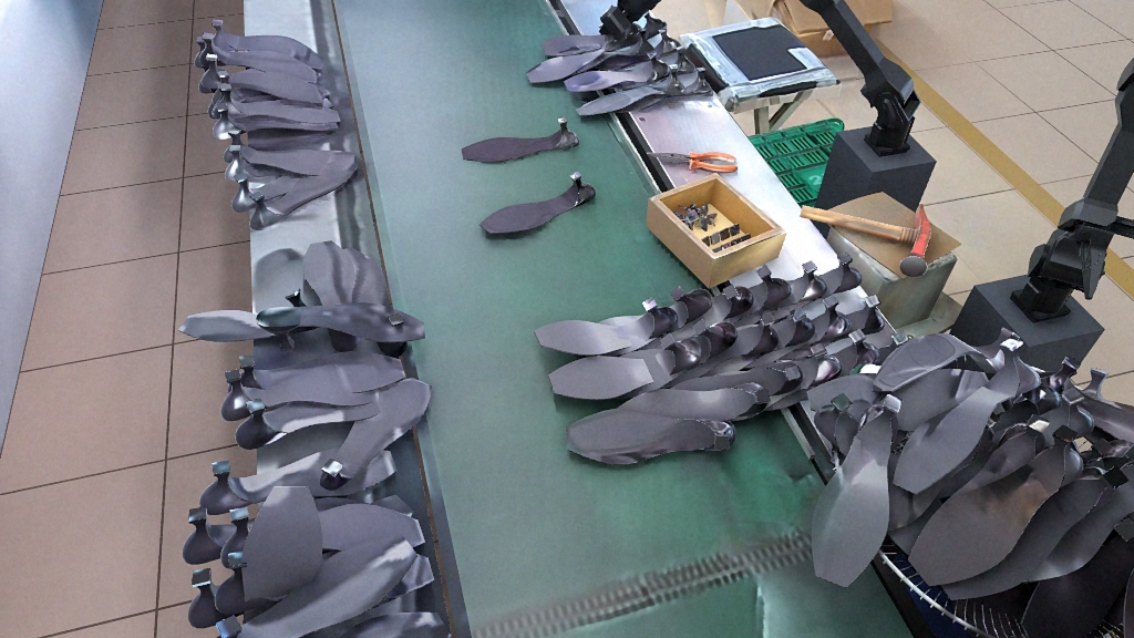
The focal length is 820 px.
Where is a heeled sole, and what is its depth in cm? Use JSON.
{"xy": [504, 152], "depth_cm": 160.3}
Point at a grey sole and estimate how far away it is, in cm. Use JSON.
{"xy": [861, 496], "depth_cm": 92.8}
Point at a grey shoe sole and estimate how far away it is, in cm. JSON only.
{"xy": [565, 68], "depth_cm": 178.8}
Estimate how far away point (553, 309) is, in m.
1.316
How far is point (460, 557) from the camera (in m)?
1.023
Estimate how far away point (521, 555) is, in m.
1.027
